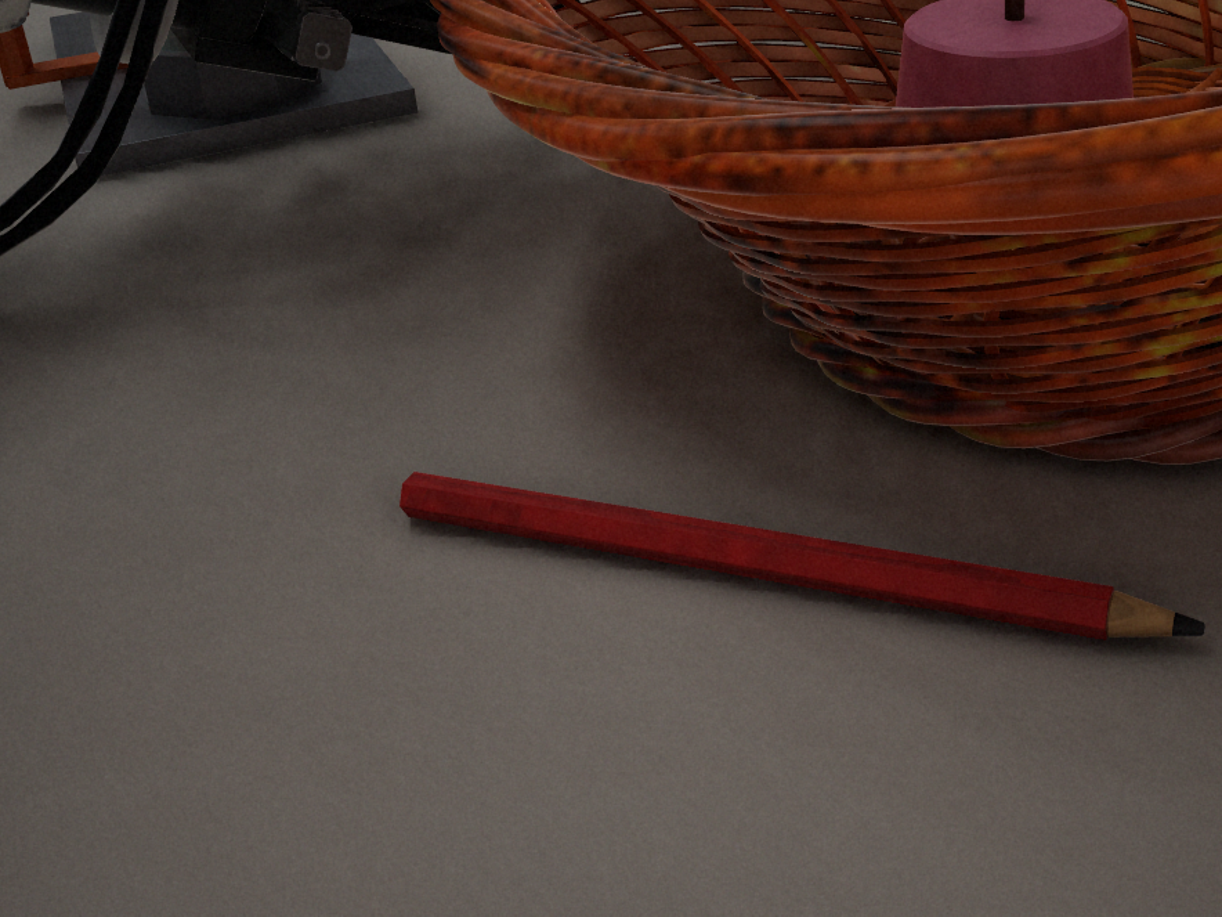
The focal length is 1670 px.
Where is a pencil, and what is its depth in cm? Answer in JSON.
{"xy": [1062, 603], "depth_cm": 25.7}
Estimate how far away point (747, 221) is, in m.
0.294
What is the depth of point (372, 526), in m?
0.306
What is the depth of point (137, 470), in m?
0.332
